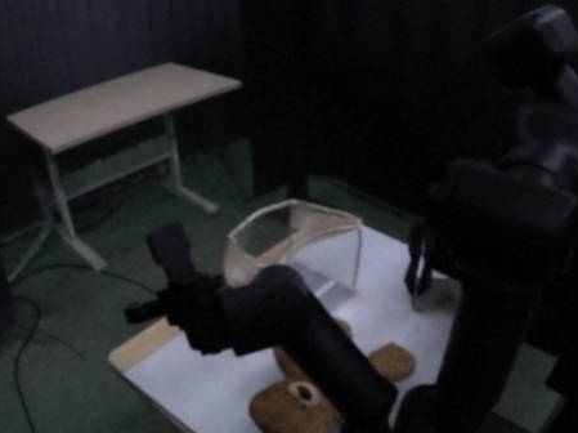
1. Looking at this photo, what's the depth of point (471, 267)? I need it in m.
About 0.50 m.
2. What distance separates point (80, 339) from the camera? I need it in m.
About 1.91 m.
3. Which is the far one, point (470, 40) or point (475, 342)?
Point (470, 40).
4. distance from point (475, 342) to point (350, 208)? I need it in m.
About 2.28 m.
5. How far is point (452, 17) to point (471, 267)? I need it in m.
About 1.62 m.
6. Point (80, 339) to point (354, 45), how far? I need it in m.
About 1.73 m.
